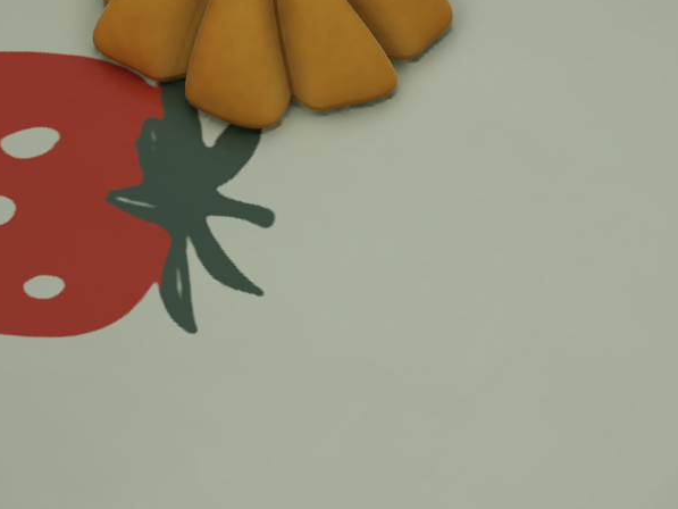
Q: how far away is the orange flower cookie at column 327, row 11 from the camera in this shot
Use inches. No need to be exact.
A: around 21 in
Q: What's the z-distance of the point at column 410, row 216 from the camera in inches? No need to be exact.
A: around 21 in
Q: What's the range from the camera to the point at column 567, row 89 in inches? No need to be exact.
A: around 22 in
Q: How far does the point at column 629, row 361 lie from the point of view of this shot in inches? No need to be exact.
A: around 21 in
